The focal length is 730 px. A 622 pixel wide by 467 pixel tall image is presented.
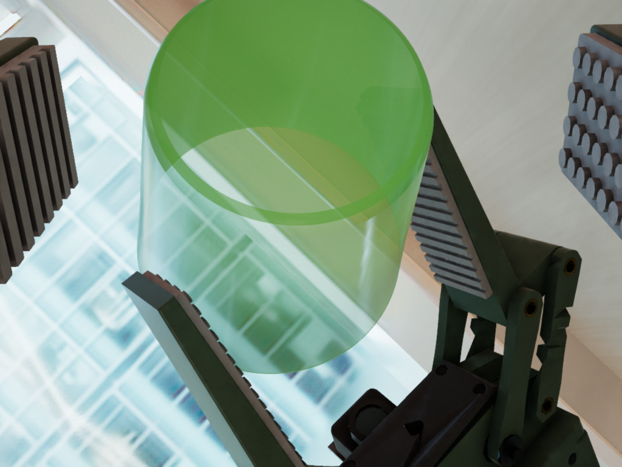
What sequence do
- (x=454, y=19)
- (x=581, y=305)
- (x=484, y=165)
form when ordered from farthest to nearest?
(x=581, y=305) > (x=484, y=165) > (x=454, y=19)

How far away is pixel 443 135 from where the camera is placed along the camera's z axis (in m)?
0.191

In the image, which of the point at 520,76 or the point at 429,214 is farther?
the point at 520,76

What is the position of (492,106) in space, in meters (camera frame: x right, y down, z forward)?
(0.129, -0.090, 0.514)

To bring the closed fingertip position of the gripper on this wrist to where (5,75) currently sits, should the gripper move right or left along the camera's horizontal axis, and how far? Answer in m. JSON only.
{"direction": "left", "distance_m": 0.038}

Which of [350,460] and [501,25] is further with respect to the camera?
[501,25]

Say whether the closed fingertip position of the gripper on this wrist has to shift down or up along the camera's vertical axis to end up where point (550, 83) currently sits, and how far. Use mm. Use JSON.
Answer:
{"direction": "up", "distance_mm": 69}

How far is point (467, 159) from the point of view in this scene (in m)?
0.608

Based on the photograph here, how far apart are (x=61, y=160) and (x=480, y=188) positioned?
557 mm

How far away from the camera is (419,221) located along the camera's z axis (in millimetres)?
215

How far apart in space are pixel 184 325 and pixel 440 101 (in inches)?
17.45

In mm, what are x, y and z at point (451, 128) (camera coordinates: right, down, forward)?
(114, -85, 586)

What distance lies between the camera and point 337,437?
0.262m

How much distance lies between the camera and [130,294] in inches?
6.78

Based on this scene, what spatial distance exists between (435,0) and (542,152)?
0.133m

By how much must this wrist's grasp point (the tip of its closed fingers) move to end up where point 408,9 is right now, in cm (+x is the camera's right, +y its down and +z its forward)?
(6.6, -13.1, 37.9)

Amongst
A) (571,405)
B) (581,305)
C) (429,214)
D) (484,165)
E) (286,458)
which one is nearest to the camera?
(286,458)

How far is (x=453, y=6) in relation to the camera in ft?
1.502

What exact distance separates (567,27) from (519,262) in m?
0.220

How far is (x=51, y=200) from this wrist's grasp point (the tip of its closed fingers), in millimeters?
45

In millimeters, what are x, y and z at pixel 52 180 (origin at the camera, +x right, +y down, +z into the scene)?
(-37, -7, 103)

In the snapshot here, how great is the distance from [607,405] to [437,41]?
1.521ft

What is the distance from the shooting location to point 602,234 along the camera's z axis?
0.540 meters

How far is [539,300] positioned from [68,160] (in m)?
0.156

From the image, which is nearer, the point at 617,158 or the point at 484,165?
the point at 617,158

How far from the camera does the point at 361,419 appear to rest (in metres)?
0.260

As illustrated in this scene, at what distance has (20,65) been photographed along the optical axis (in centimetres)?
9.4
